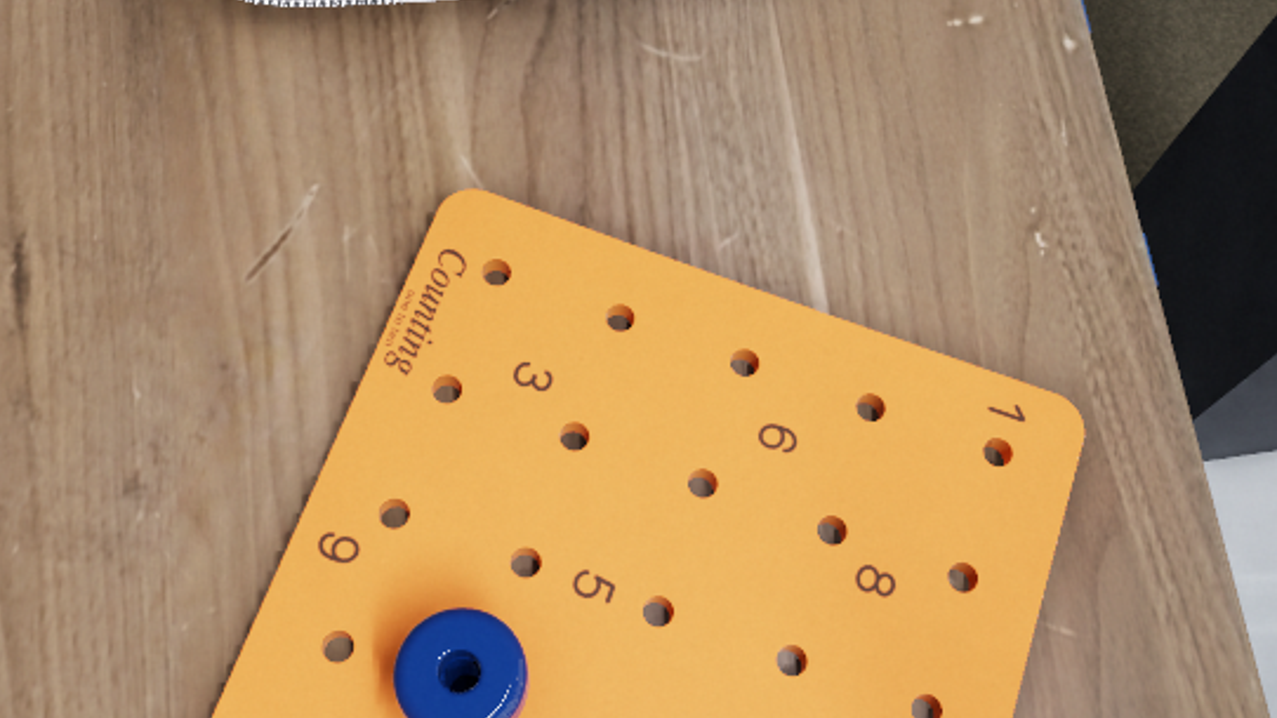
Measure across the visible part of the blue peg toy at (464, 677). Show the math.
Physical size ≈ 3.4 cm
Opposite edges: (394, 677), (530, 677)
Apparent size = 530 − 394 = 136 px
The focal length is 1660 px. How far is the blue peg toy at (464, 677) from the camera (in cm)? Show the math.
Distance = focal length × physical size / apparent size = 1660 × 3.4 / 136 = 41.5 cm
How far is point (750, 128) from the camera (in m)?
0.536
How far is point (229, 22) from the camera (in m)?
0.534
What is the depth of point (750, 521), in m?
0.476
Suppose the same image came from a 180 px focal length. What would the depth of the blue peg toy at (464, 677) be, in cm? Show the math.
Distance = focal length × physical size / apparent size = 180 × 3.4 / 136 = 4.5 cm
